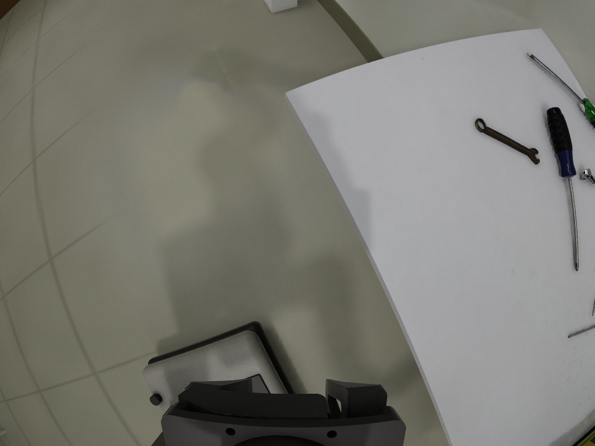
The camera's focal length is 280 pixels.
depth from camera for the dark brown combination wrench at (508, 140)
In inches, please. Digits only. 11.9
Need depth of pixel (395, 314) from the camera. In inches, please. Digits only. 11.7
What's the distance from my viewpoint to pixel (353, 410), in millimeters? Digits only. 117
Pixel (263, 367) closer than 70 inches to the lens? yes
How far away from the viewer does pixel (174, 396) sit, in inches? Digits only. 30.8
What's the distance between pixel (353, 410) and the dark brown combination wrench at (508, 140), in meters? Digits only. 0.382
